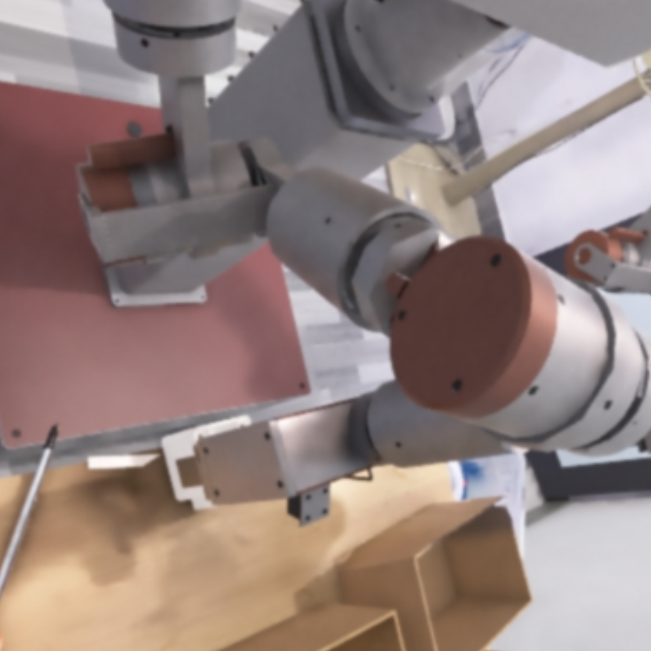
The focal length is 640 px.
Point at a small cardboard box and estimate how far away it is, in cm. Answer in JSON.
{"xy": [470, 550], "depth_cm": 70.8}
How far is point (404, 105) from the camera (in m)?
0.637
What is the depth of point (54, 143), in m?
1.043
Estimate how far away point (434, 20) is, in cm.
56.7
